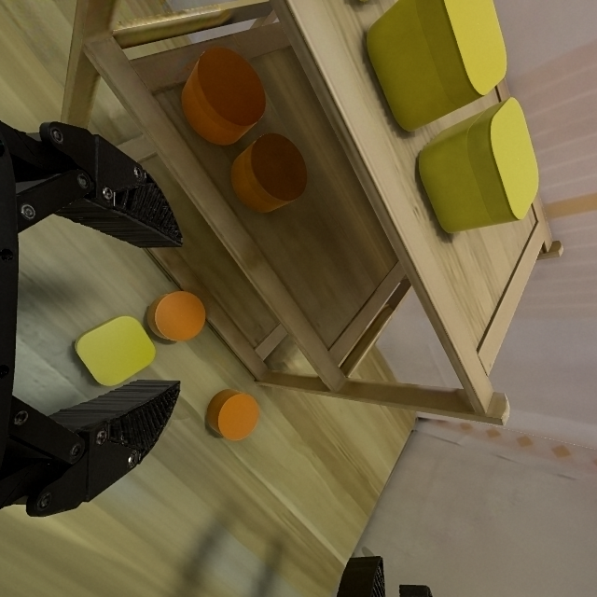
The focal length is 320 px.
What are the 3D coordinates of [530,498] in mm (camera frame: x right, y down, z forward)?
(351, 303, 483)

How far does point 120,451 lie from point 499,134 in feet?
0.720

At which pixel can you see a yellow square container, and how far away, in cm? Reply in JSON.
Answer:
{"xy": [452, 186], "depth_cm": 17.0}

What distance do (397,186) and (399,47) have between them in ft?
0.196

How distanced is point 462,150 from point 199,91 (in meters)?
0.168

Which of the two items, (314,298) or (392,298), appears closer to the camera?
(314,298)

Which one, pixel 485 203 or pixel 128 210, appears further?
pixel 485 203

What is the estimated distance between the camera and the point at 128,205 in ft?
0.446

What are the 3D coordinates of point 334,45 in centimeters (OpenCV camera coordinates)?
(1.6, -11.0, 13.8)

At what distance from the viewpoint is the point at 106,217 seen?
0.132 meters

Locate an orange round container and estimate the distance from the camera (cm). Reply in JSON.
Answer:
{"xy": [192, 104], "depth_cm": 22.2}

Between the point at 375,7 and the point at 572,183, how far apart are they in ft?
0.811

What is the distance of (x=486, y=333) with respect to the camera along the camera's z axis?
21.9cm

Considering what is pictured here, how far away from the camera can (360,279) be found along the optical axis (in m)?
0.347

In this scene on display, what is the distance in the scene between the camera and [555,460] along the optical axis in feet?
1.591

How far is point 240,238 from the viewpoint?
0.258 metres

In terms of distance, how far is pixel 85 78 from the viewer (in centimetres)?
22.8

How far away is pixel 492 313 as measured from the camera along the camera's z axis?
0.757 ft

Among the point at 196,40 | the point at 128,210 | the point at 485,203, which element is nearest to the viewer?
the point at 128,210
